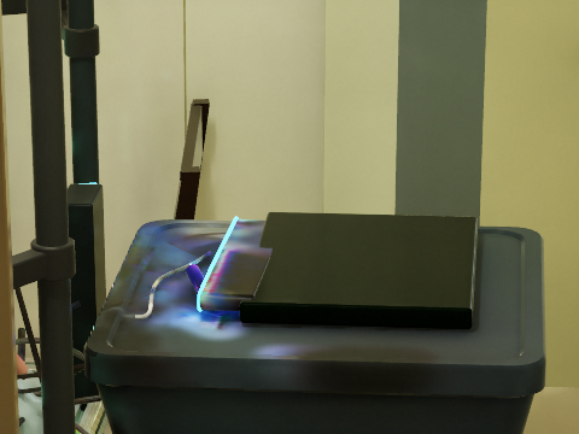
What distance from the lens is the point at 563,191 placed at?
3.76 metres

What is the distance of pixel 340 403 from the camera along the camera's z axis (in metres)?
2.29

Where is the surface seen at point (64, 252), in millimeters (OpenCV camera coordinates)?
(-202, 32, 2182)

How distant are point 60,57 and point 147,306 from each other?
14.48 inches

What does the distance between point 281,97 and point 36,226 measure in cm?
152.7

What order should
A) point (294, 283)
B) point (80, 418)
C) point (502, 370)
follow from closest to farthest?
point (502, 370) → point (294, 283) → point (80, 418)

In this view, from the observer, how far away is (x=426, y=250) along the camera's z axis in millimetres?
2492

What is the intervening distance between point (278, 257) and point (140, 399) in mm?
252

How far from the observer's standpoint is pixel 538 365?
2.26 m

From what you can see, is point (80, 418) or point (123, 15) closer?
point (80, 418)

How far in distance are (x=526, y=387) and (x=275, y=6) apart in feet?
4.83

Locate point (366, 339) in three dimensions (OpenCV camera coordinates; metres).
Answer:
(0.073, 0.117, 2.328)

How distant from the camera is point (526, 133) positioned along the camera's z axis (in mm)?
3726

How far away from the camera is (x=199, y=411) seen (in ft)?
7.56

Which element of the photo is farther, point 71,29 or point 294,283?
point 71,29

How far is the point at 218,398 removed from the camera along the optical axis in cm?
229.5

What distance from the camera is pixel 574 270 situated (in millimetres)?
3809
